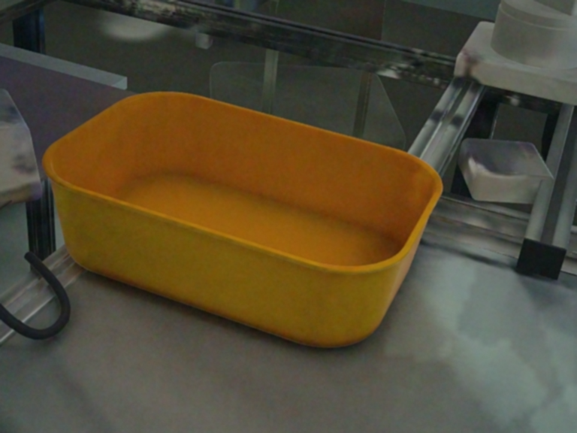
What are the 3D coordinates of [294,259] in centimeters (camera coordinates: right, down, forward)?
(0.3, 2.4, 47.9)

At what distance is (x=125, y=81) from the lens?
839 mm

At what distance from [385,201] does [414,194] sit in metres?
0.028

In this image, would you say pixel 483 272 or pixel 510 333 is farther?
pixel 483 272

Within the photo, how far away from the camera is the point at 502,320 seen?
563 mm

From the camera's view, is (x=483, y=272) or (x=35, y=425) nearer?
(x=35, y=425)

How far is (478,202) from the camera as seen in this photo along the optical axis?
696 mm

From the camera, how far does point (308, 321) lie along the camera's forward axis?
505mm

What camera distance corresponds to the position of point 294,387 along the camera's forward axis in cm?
49.1

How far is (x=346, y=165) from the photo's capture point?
622mm

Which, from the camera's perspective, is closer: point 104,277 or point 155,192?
point 104,277

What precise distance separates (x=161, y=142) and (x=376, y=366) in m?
0.256

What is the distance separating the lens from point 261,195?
65.6 centimetres

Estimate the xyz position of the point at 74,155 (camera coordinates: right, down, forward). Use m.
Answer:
(-0.145, -0.041, 0.582)

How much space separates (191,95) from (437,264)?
22.2 centimetres

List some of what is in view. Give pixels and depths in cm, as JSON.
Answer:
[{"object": "orange bin", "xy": [298, 252], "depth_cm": 60.2}]

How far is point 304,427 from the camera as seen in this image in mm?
465
